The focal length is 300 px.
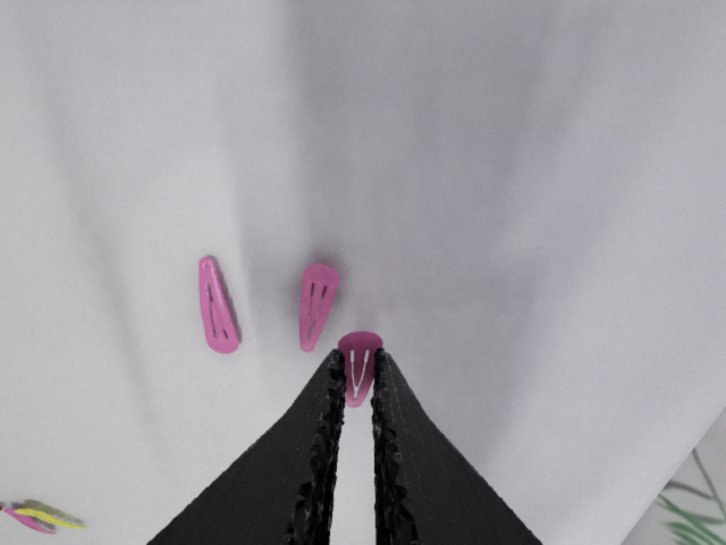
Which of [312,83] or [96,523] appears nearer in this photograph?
[312,83]

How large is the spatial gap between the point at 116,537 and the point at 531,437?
0.313 metres

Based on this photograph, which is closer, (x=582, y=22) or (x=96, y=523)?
(x=582, y=22)

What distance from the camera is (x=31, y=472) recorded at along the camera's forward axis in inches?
7.45

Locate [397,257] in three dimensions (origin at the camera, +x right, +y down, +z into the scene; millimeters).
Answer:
(12, -5, 108)

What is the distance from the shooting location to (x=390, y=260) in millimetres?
109

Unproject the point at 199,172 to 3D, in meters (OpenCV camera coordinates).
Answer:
(-0.051, -0.031, 0.095)

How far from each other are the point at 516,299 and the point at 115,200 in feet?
0.475

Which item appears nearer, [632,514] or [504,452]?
[504,452]

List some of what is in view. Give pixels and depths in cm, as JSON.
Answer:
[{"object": "pink hair clip", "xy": [222, 323], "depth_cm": 11.9}, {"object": "yellow hair clip", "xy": [28, 511], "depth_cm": 20.7}]

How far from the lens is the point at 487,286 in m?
0.113

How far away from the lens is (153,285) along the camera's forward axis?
0.116 metres

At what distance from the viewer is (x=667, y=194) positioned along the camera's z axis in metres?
0.095

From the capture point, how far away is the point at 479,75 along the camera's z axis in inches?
3.16

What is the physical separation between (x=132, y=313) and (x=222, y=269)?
4.7cm

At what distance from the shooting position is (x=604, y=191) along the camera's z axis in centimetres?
9.5

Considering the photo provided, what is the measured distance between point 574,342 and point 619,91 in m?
0.091

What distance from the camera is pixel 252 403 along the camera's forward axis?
0.150 meters
